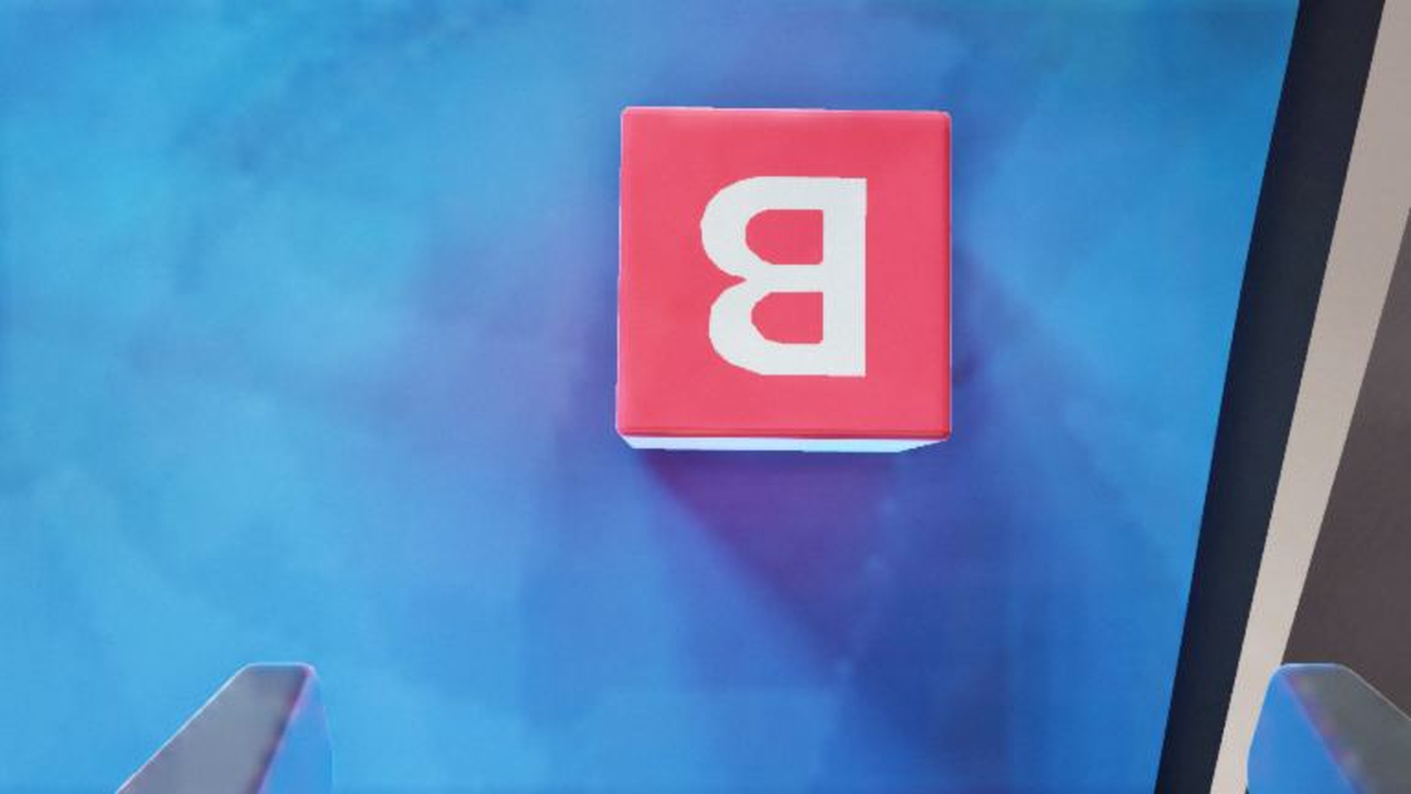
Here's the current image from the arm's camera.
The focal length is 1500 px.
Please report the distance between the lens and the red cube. About 5.3 inches.
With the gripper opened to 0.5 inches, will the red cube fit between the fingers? No.
